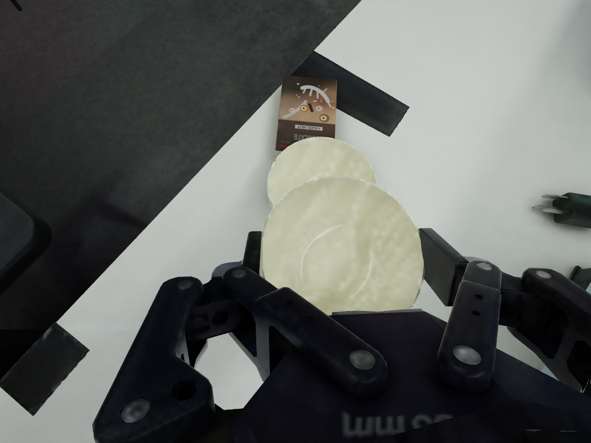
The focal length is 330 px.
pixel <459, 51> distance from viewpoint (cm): 33.4
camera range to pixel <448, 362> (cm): 7.6
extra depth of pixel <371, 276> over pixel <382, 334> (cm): 9.4
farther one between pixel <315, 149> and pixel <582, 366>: pixel <315, 149>
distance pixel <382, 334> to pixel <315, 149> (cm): 18.9
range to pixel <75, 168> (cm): 110.3
